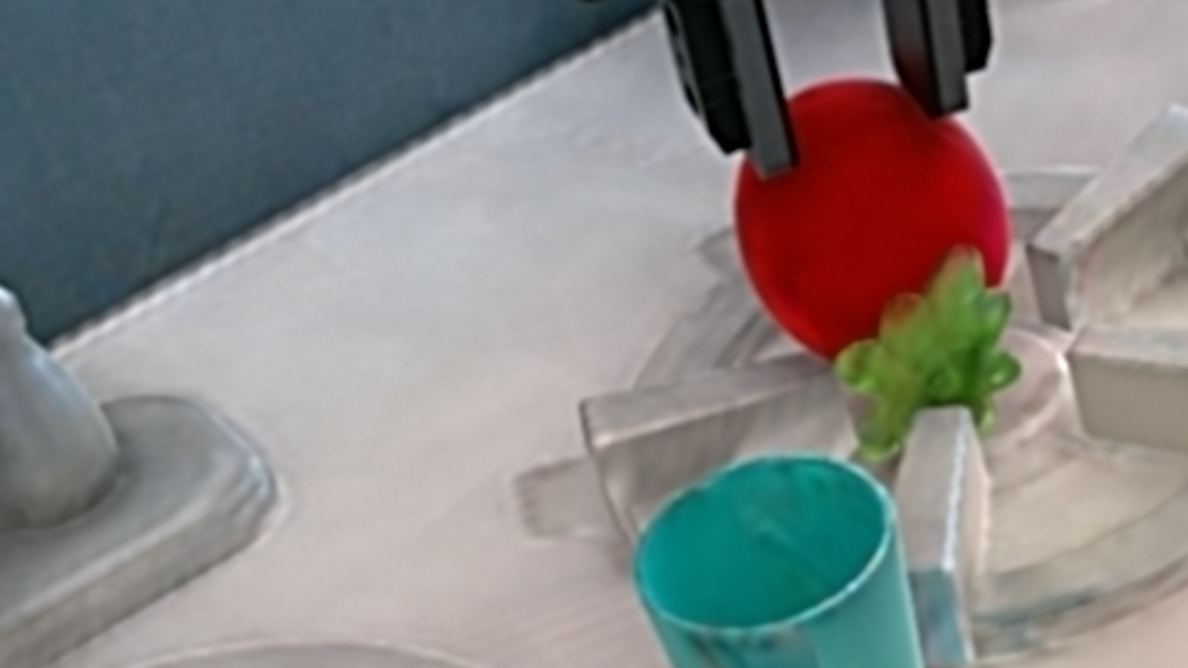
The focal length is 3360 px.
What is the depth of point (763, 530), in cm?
52.4
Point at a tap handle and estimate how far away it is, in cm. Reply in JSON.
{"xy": [40, 446], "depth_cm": 61.7}
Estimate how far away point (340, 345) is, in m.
0.666
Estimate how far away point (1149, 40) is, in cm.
68.4
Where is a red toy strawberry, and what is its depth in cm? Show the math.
Pixel: (929, 209)
Edges: (752, 289), (1009, 238)
Apparent span = √((1009 − 752)² + (289 − 238)²) = 262 px
Real span ≈ 4.5 cm
Distance from the camera = focal length × real span ÷ apparent span = 3360 × 4.5 ÷ 262 = 57.7 cm
